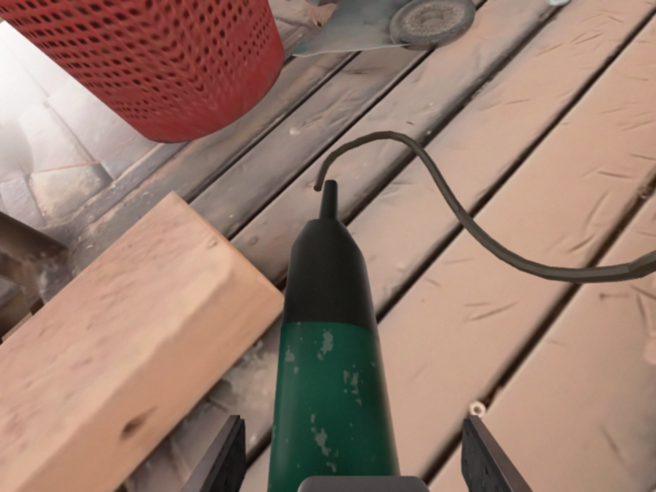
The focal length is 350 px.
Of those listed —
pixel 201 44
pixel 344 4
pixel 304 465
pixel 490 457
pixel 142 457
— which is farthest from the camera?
pixel 344 4

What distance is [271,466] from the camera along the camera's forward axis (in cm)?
15.0

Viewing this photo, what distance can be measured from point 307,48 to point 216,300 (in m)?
0.320

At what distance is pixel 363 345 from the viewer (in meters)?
0.170

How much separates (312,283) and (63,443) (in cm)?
14.3

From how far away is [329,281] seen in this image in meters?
0.193

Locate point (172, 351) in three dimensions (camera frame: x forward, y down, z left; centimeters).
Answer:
(19.8, 5.8, 8.4)

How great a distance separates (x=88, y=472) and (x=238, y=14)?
35.4 centimetres

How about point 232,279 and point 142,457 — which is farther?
point 142,457

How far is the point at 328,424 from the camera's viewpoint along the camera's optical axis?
0.486ft

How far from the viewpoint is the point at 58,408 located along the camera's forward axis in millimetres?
173

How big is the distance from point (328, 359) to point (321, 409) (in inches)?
0.86

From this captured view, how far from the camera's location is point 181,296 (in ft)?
0.597

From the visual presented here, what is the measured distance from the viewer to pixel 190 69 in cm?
31.8

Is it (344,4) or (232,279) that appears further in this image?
(344,4)

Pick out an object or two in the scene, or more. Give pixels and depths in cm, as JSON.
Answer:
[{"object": "worn grey grinding disc", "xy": [411, 20], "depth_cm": 35.8}, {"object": "dark grinder power cord", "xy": [644, 268], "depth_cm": 12.3}, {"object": "green angle grinder", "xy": [334, 340], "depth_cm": 17.0}]

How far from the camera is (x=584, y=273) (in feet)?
0.468

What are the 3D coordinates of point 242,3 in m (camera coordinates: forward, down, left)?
(0.319, -0.215, 0.075)
